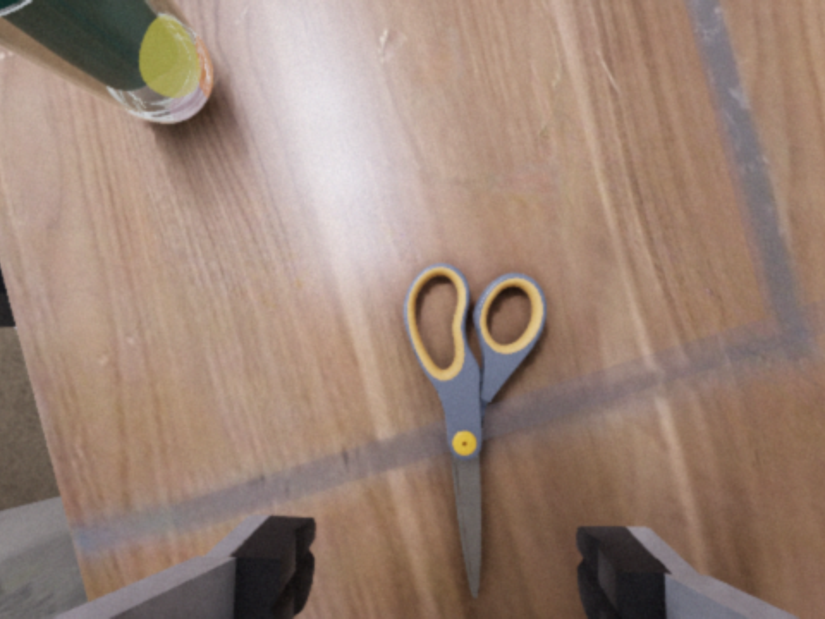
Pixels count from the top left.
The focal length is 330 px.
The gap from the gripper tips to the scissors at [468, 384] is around 12.0 cm.
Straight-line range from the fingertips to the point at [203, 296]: 20.9 cm.
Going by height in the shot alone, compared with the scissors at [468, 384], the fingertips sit lower.
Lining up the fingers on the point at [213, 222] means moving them 14.5 cm left and 12.1 cm up.
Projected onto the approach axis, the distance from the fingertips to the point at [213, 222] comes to 11.8 cm.
